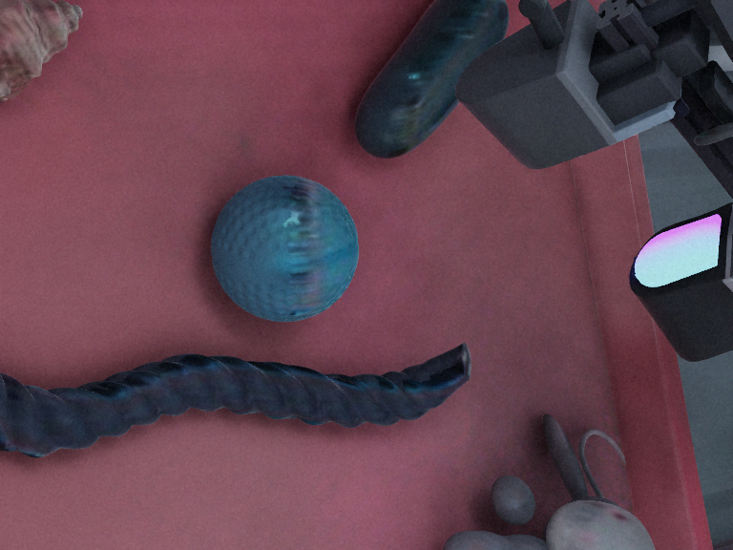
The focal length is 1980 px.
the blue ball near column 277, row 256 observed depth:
0.537 m.
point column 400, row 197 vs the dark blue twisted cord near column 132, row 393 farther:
Point column 400, row 197.
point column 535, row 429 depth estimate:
0.632 m.
